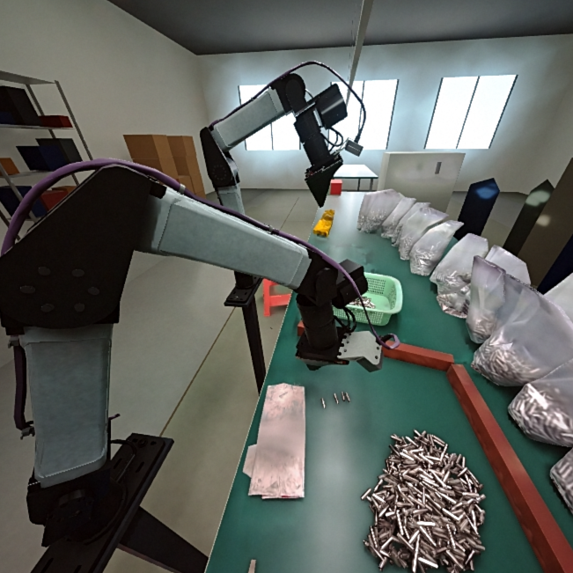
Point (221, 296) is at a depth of 2.195 meters.
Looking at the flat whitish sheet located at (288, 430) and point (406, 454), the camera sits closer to point (406, 454).
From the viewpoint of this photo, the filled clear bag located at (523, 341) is 0.427 meters away.
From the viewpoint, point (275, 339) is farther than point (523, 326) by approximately 1.227 meters.
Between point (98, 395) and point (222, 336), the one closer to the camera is point (98, 395).
